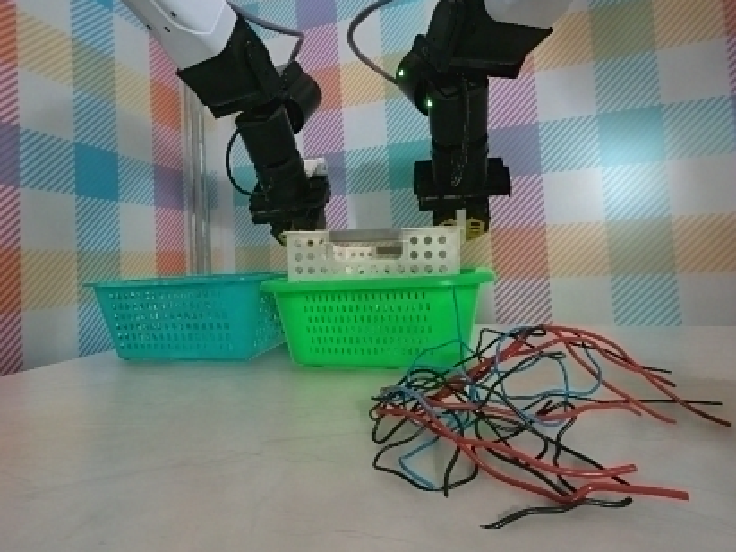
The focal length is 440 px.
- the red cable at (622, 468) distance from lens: 8.7 inches
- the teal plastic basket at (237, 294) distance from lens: 20.1 inches
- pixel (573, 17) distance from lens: 28.8 inches
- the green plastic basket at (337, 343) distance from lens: 18.9 inches
